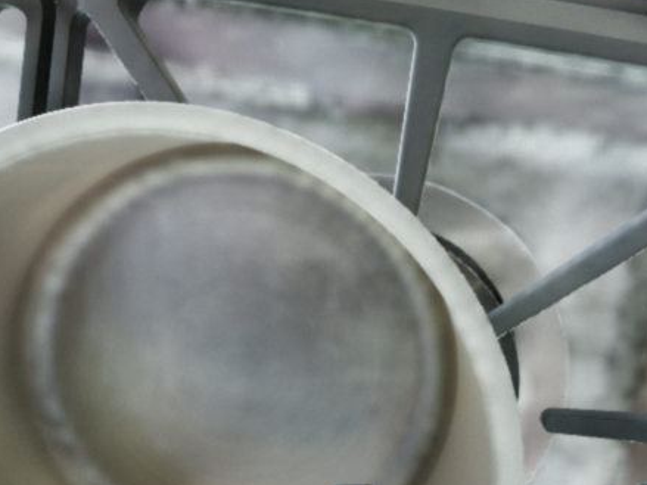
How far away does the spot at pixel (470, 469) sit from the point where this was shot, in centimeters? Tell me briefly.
The range from the camera to the spot at pixel (470, 469) is 24.6 cm.

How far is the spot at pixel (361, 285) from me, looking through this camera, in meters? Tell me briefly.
The spot at pixel (361, 285) appears at a camera distance of 0.302 m.

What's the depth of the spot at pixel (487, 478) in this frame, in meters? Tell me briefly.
In camera coordinates, the spot at pixel (487, 478) has a depth of 0.220 m.

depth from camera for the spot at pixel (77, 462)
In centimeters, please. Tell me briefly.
Measured from the camera, the spot at pixel (77, 462) is 32.0 cm away.

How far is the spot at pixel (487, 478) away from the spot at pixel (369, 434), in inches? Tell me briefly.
Going straight from the spot at pixel (487, 478) to the spot at pixel (369, 434) covers 3.6 in.

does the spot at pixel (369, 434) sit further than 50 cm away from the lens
nope

